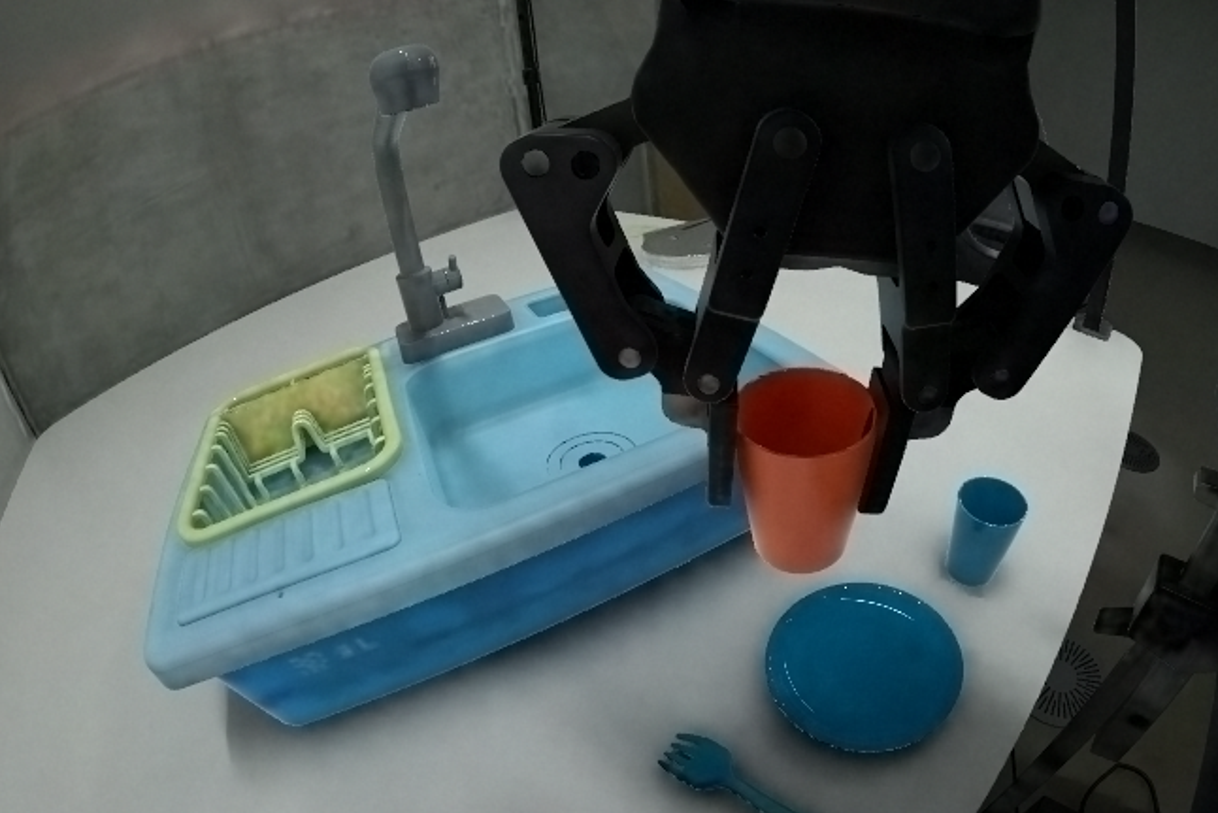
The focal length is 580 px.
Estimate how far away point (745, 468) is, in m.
0.15
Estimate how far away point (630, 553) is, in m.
0.29
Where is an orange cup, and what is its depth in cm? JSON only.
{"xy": [785, 483], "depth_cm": 14.4}
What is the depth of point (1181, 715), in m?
0.68
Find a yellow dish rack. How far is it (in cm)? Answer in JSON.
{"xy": [264, 436], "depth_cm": 34.9}
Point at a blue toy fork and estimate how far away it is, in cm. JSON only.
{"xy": [709, 774], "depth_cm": 21.7}
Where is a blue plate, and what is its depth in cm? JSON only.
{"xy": [841, 680], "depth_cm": 25.3}
